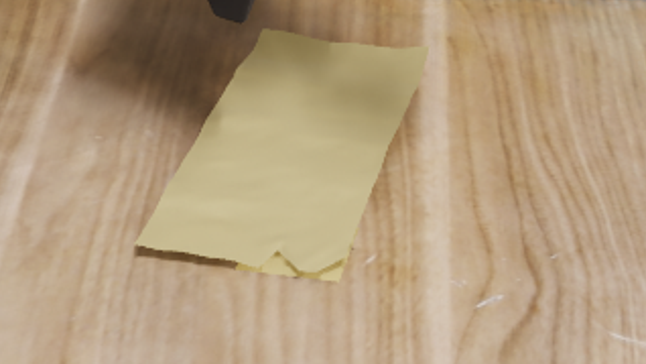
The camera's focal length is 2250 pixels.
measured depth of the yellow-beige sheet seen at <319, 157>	94.8 cm
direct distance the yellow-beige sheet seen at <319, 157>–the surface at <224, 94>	7.0 cm
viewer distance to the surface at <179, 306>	85.2 cm
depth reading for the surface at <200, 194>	91.6 cm
